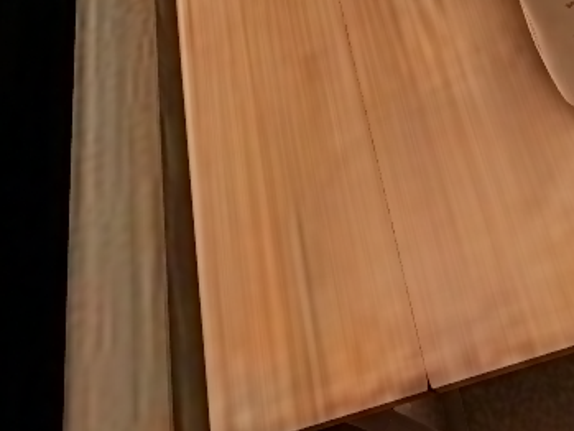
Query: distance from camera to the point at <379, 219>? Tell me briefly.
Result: Depth: 517 millimetres.
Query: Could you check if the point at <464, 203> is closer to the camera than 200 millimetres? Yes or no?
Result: no
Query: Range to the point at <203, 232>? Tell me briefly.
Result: Looks like 587 millimetres.
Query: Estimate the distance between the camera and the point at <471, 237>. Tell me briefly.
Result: That's 480 millimetres.
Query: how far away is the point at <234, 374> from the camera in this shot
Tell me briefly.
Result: About 529 millimetres from the camera.
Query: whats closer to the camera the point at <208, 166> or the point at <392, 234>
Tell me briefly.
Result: The point at <392, 234> is closer to the camera.
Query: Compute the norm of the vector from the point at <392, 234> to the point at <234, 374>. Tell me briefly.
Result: That's roughly 136 millimetres.
